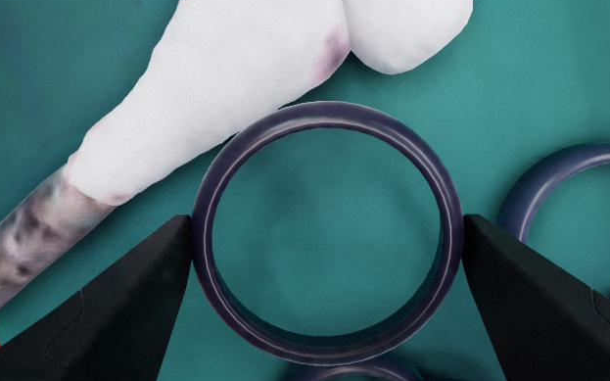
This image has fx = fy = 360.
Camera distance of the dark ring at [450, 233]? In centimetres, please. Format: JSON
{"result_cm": 9.9}

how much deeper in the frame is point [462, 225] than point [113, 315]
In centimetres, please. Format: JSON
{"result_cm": 3.3}

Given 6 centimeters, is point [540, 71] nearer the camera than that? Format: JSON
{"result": false}

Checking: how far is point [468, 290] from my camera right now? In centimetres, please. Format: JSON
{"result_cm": 16.6}

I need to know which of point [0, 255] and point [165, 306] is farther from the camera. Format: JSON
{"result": "point [0, 255]"}

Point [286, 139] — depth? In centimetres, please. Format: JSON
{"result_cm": 15.1}

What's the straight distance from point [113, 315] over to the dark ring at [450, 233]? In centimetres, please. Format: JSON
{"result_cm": 8.4}

